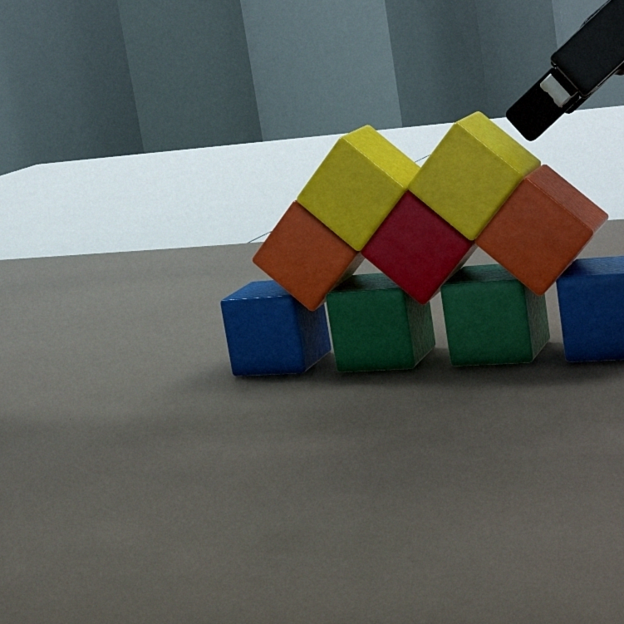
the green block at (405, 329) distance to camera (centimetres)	88.5
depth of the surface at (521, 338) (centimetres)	86.2
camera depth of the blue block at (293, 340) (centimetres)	91.5
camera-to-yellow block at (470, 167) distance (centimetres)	84.6
